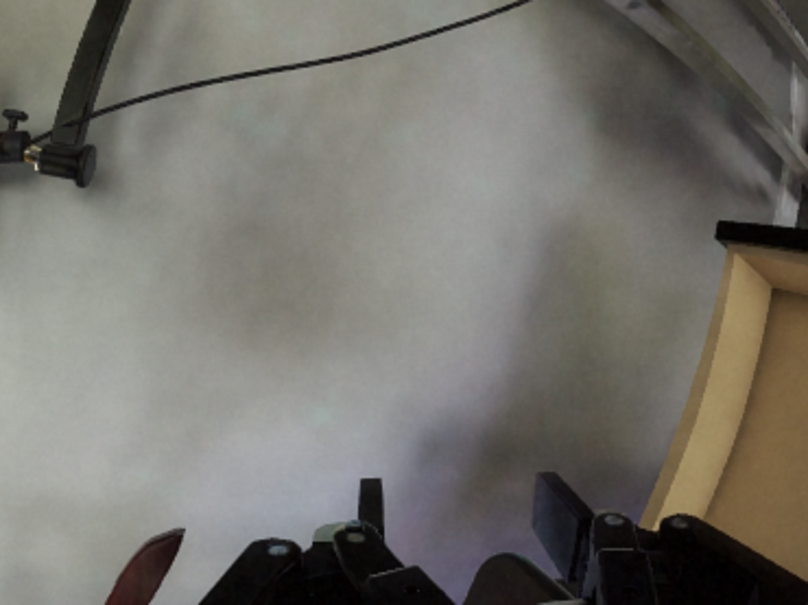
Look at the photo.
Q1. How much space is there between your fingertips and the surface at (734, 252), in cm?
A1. about 23 centimeters

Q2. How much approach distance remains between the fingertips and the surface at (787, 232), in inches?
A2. about 2 inches

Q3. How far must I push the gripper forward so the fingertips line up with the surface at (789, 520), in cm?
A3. about 5 centimeters

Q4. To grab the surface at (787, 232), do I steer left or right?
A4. right

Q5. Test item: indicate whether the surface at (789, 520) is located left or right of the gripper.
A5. right

